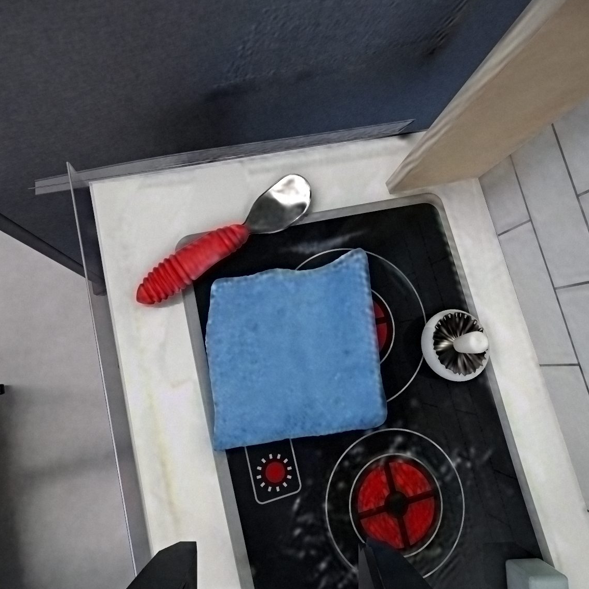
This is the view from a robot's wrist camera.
the blue cloth at column 316, row 349 depth (cm): 26.8
camera-to-red handled utensil at column 290, row 191 distance (cm): 28.6
Euclidean distance the cube at column 529, row 576 to the blue cloth at column 316, row 349 (cm): 17.9
estimated depth of the cube at column 529, row 576 (cm): 25.3
depth reading for the surface at column 138, row 459 (cm): 25.2
depth gap the surface at column 87, row 359 vs the surface at column 257, row 407 (cm): 49.0
the surface at column 297, row 558 observed depth (cm): 25.4
